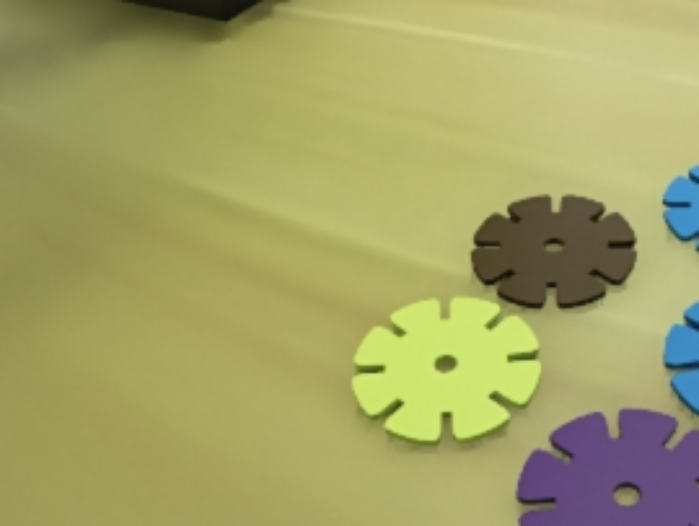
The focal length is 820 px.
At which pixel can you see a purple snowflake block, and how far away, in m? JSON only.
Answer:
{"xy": [596, 483], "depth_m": 0.118}

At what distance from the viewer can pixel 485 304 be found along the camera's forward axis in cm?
15.1

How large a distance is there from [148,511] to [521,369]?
68 mm

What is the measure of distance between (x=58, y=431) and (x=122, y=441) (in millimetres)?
15

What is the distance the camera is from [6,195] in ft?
0.706

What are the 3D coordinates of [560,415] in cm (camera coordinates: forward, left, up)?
(13.1, -3.4, -2.6)

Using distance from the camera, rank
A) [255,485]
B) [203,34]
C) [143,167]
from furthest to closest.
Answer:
[203,34], [143,167], [255,485]

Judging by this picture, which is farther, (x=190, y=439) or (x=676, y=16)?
(x=676, y=16)

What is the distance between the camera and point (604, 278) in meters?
0.150

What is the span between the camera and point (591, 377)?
0.135 meters

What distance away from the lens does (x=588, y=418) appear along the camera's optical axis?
0.416 feet

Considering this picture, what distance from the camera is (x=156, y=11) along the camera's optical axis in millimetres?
296

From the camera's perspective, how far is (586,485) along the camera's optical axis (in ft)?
0.386

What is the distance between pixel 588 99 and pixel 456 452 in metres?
0.109

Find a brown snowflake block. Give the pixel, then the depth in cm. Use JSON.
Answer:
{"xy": [524, 237], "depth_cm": 16.2}

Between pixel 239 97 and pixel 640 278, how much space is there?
0.130 meters

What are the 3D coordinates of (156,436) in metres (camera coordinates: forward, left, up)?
(0.144, 0.035, -0.031)

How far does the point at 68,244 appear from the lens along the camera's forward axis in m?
0.193

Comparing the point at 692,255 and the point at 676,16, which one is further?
the point at 676,16
